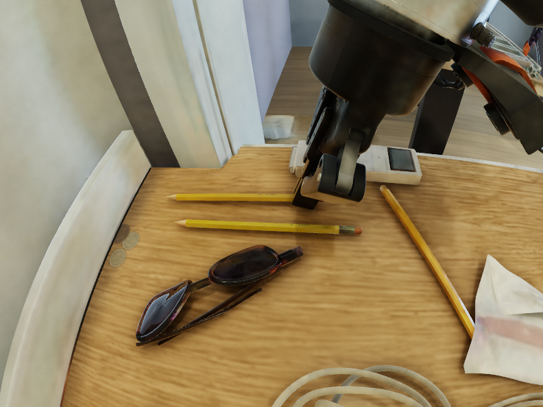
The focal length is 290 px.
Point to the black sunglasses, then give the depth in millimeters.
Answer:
(260, 261), 221 millimeters

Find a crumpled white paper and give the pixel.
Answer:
(521, 328)

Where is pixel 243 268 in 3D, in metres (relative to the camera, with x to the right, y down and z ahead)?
(-0.022, 0.050, 0.217)

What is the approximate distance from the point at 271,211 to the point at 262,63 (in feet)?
5.003

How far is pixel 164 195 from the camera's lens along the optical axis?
0.983 feet

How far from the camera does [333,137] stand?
0.159m

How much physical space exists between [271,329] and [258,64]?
1.521 m

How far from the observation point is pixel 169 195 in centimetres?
29.8

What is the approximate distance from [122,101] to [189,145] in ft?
0.332

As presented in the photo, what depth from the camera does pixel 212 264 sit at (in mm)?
237

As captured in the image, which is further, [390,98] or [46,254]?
[46,254]

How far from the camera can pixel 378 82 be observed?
127 mm

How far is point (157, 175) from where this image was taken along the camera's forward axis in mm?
323

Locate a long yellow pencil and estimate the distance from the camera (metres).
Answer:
(321, 229), 0.236 metres

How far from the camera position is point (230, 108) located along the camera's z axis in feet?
0.981

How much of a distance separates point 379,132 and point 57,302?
1.589 m

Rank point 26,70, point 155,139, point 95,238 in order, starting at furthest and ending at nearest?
point 155,139 → point 95,238 → point 26,70

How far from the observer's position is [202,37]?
21.7 cm

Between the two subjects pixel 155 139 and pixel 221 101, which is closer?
pixel 221 101

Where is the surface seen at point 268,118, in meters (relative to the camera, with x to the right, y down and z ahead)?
(-0.024, -0.511, 1.674)
